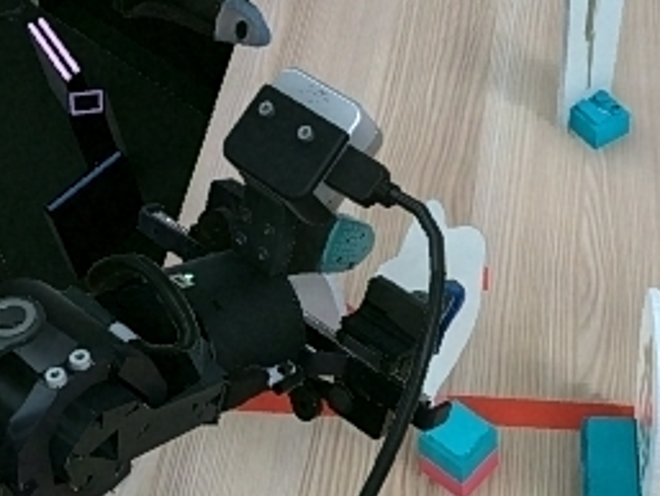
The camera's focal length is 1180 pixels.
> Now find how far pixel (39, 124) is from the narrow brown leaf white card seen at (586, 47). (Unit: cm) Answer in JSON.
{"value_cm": 124.3}
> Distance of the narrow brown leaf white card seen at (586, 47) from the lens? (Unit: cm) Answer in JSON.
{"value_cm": 80.2}
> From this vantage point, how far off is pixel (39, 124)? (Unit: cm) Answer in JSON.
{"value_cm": 188.0}
